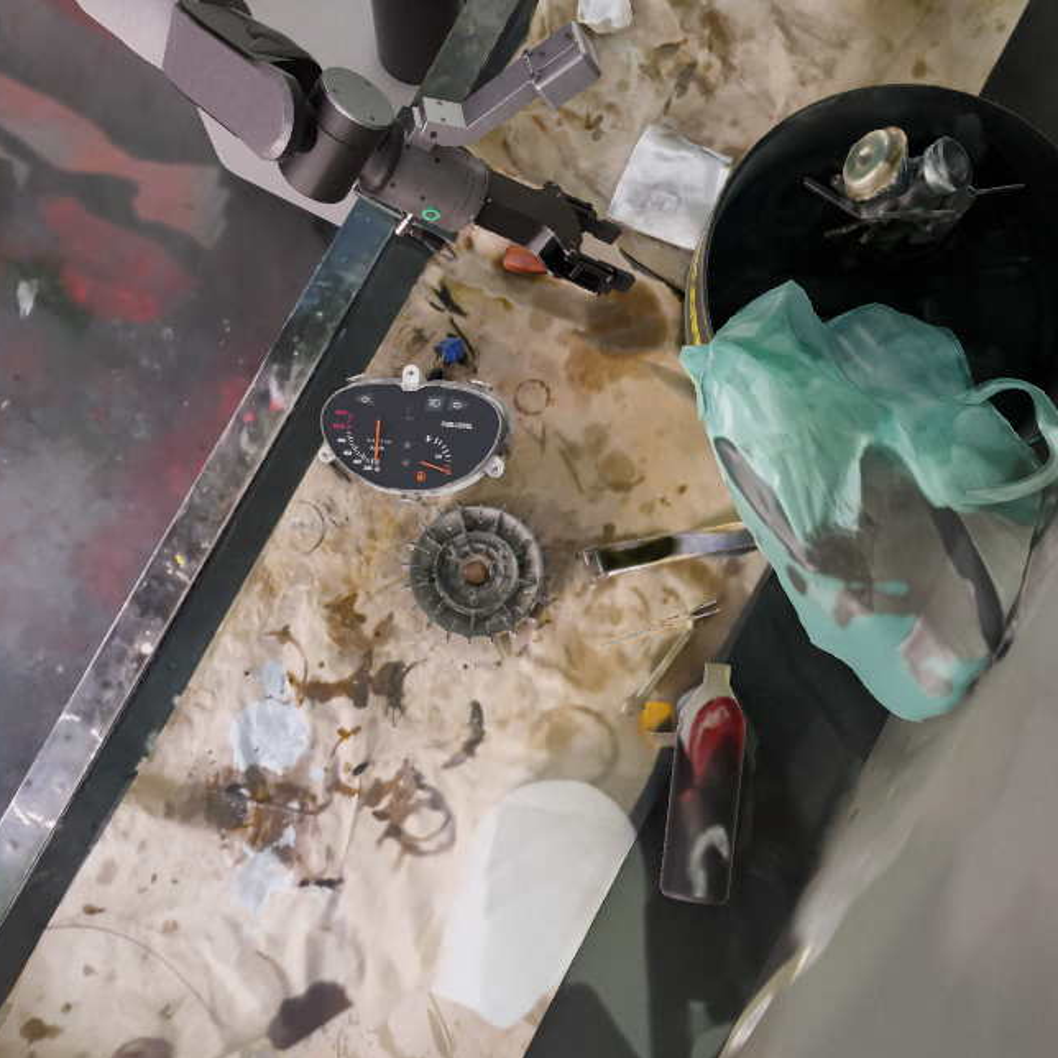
Set the gripper width for the dark bottle at 695,772: how wide is it?
A) 11.3 cm B) 6.3 cm C) 20.2 cm D) 3.5 cm

B)

